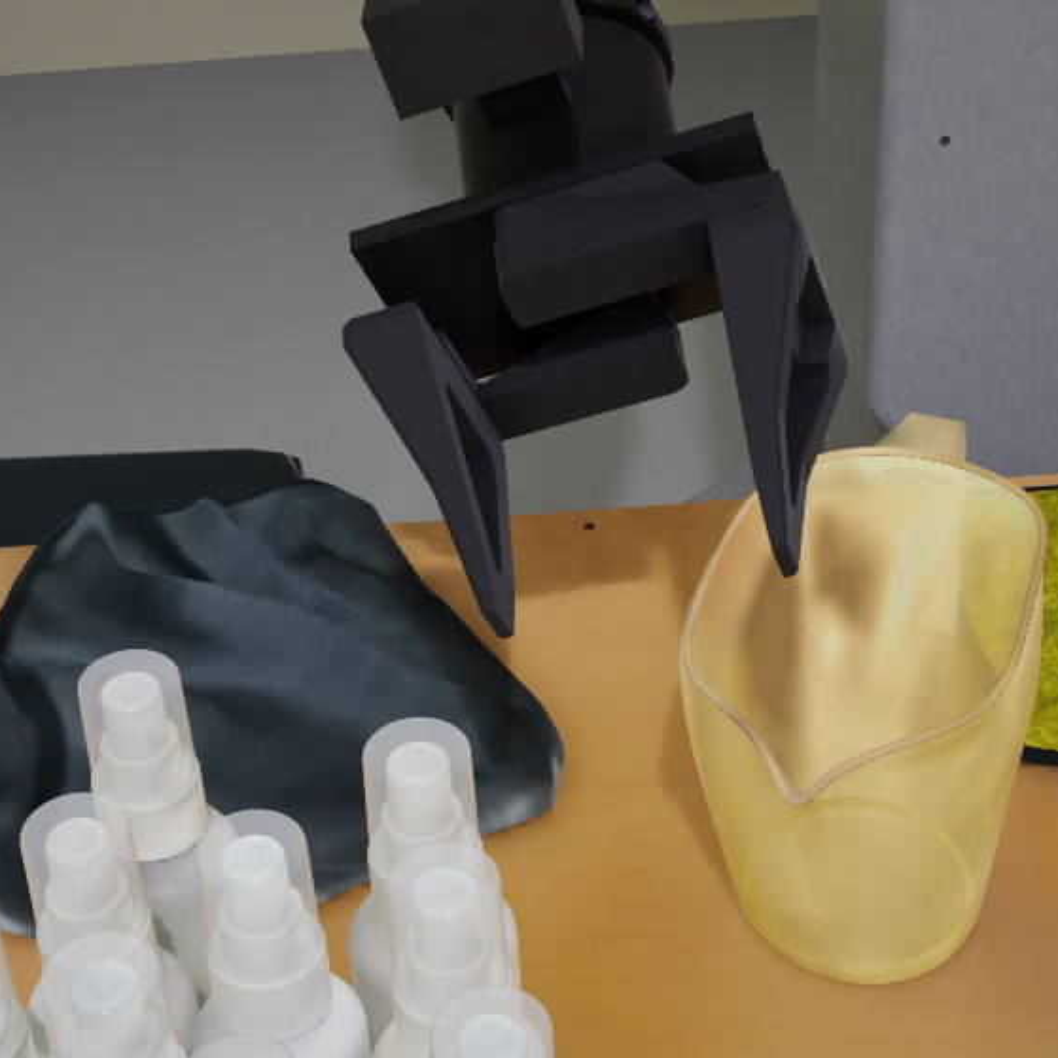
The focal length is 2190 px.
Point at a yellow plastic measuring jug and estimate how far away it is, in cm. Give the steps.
Location: (850, 731)
Edges: (803, 968), (903, 420)
Size in the image = sqrt((903 - 803)**2 + (968 - 420)**2) = 557 px
True size ~ 15.3 cm
Distance from the camera = focal length * true size / size in the image = 2190 * 15.3 / 557 = 60.2 cm
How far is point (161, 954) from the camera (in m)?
0.47
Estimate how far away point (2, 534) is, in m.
1.32
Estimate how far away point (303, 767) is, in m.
0.66
